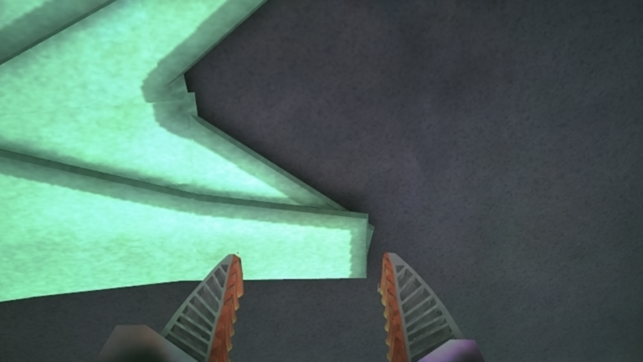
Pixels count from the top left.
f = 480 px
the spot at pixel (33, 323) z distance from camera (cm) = 21
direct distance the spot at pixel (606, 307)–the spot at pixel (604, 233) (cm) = 6
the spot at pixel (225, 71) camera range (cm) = 16
